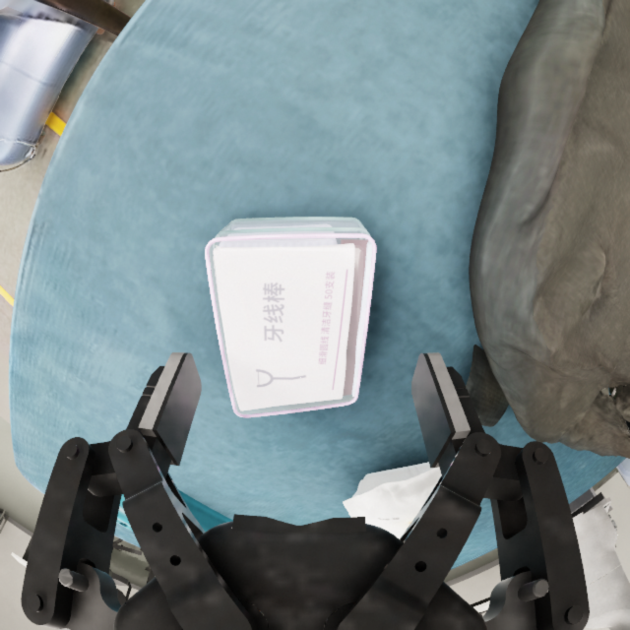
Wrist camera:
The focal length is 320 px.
The forward distance from the fingertips along the gripper's axis to the white plastic box seen at (x=294, y=264) is 13 mm.
The forward offset of the point at (x=524, y=167) from the gripper's fingertips along the gripper's pointing direction is 12 mm.
The remaining forward travel before the fingers are even with the point at (x=568, y=128) is 9 mm.
The TCP must translate sideways to align with the white plastic box seen at (x=294, y=264), by 4 mm to the left.
Along where the gripper points, the separation between its tips and the point at (x=513, y=189) is 14 mm.
The lateral correction needed for the point at (x=513, y=189) is to the right.
